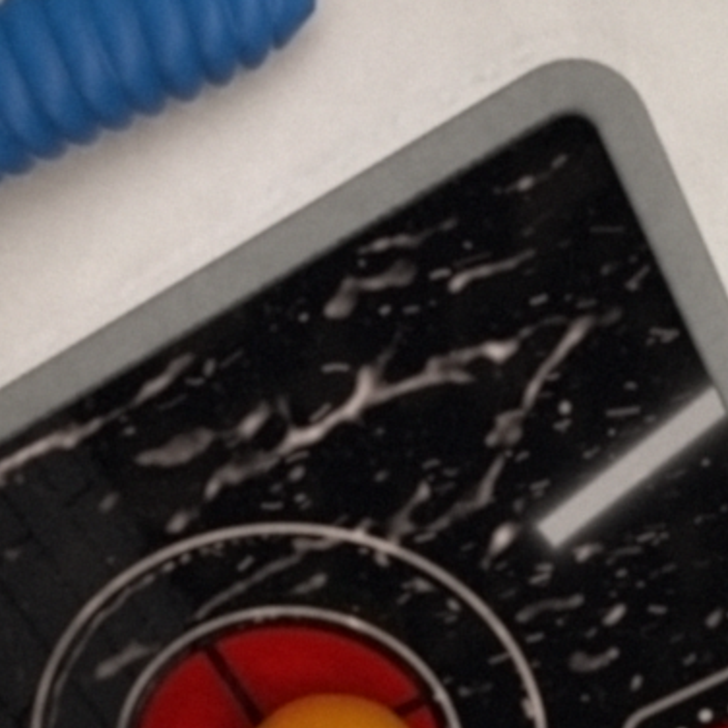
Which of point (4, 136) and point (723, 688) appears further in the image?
point (723, 688)

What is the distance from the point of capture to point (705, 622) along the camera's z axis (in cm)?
11.9

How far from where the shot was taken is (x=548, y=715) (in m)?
0.121

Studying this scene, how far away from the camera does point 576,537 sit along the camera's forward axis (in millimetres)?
117

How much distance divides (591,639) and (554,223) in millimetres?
72

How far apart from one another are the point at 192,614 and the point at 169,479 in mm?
25

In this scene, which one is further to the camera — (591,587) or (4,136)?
(591,587)

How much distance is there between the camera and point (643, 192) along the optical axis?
0.367ft

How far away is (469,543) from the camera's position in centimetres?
11.7

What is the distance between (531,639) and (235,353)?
0.072 meters

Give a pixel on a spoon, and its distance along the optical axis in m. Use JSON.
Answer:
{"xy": [206, 18], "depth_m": 0.096}

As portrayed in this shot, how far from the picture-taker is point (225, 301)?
0.370 feet

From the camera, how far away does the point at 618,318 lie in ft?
0.368

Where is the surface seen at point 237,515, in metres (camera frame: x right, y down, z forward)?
(-0.022, 0.026, 0.115)

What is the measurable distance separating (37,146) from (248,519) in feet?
0.211

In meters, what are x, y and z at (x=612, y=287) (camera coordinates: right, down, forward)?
(0.040, -0.012, 0.112)

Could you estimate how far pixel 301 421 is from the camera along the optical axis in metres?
0.113
